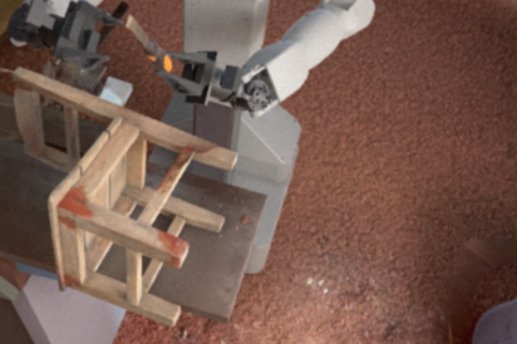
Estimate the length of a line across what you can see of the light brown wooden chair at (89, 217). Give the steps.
Real span ≈ 40.0 cm
Edge pixels: (61, 292), (132, 110)
Span in the image = √((132 - 61)² + (292 - 110)²) = 195 px
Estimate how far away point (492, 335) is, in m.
1.998
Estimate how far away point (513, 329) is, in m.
1.880
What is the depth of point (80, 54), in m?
1.083
